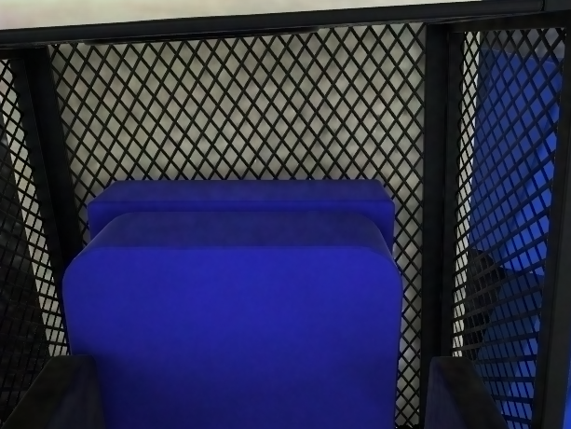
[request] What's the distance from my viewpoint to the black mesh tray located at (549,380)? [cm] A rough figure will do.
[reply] 8
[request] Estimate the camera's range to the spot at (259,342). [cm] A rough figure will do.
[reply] 10
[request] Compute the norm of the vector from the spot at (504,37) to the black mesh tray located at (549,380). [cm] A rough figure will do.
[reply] 13
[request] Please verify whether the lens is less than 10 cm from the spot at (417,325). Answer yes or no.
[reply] no
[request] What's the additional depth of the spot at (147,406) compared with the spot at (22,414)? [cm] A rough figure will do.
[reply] 2
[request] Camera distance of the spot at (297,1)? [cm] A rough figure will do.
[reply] 12
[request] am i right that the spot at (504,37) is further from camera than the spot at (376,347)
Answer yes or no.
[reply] yes
